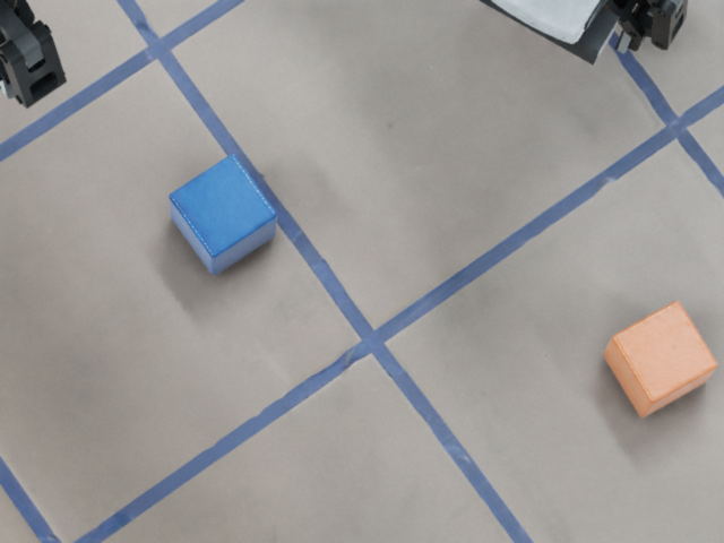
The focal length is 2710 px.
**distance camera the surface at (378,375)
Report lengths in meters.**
1.72

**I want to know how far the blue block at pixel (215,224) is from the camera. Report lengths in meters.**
1.68

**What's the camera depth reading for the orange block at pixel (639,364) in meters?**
1.67

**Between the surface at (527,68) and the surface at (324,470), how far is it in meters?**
0.30

